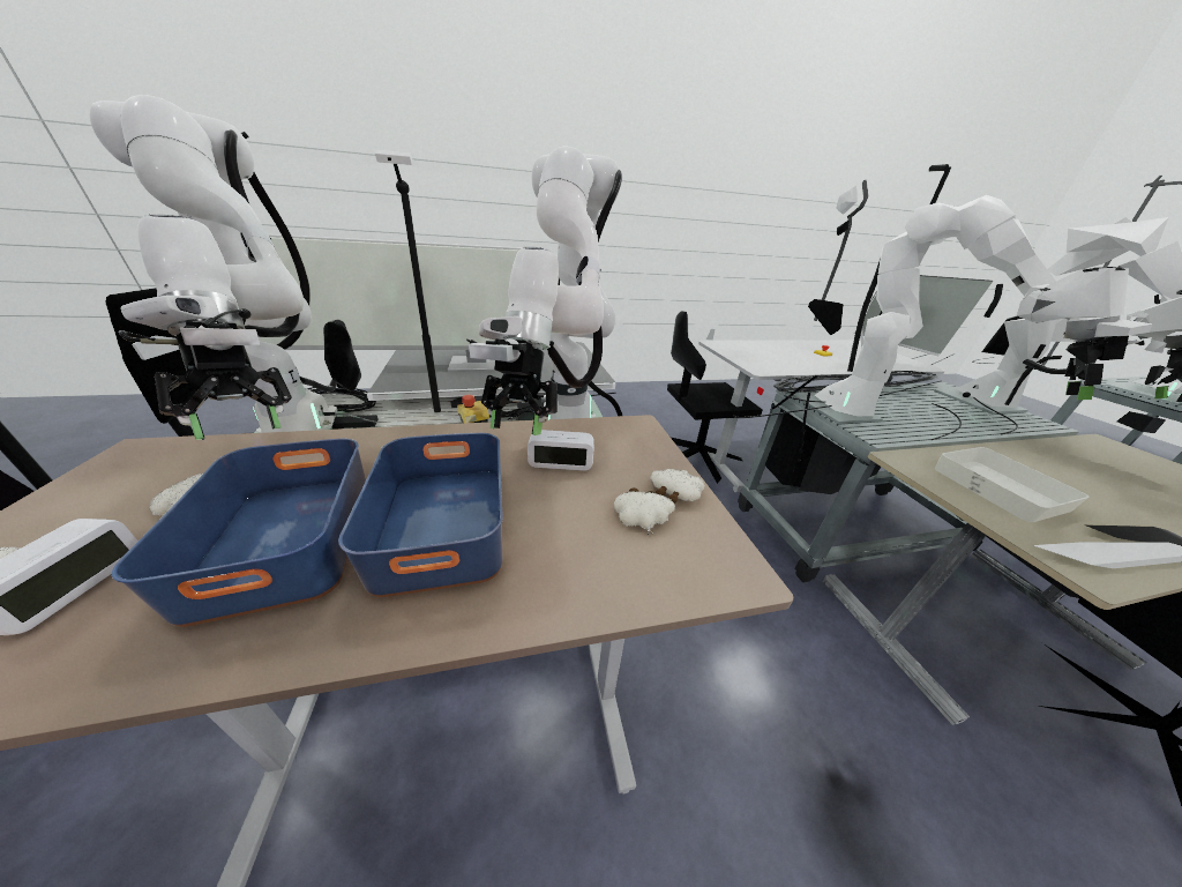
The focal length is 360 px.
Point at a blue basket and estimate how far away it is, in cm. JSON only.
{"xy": [253, 553], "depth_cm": 52.0}
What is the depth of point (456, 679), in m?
1.209
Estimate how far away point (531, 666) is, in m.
1.258
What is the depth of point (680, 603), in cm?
50.6
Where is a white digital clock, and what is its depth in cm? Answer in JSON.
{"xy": [539, 454], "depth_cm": 74.7}
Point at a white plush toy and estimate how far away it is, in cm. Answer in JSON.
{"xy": [652, 507], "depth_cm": 62.0}
